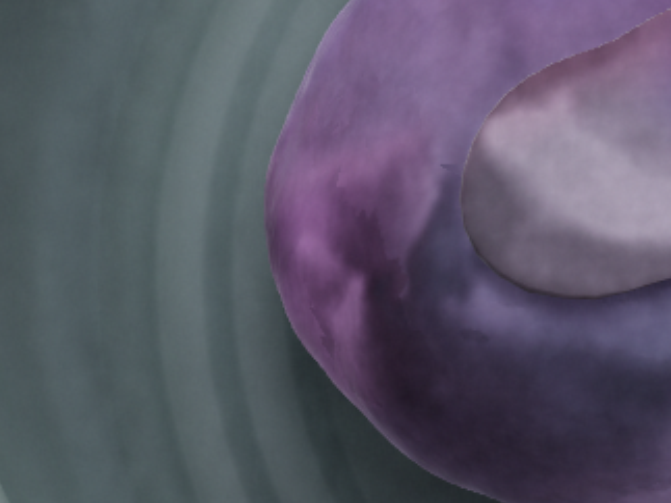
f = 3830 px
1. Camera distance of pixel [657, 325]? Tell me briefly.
Looking through the camera, pixel [657, 325] is about 35.5 cm away.
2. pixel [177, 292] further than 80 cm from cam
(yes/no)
No.
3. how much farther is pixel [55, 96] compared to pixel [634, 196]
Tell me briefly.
The difference in camera distance, pixel [55, 96] minus pixel [634, 196], is 6.7 cm.
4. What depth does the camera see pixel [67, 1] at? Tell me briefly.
The camera sees pixel [67, 1] at a depth of 42.9 cm.
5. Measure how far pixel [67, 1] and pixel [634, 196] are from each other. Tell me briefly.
The 3D distance between pixel [67, 1] and pixel [634, 196] comes to 9.5 cm.
